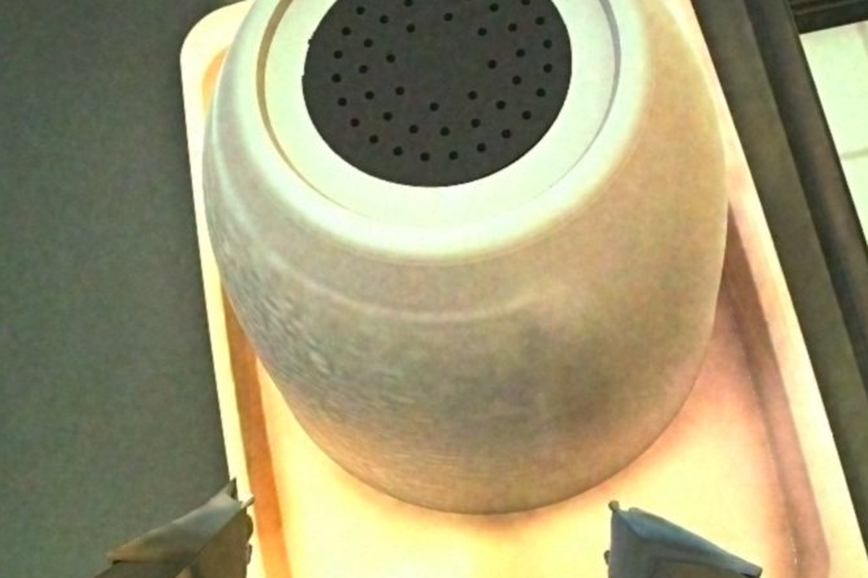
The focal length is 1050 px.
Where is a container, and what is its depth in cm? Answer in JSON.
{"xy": [377, 339], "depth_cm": 19.0}
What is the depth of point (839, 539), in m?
0.251
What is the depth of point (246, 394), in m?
0.284
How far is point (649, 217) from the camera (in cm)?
18.5
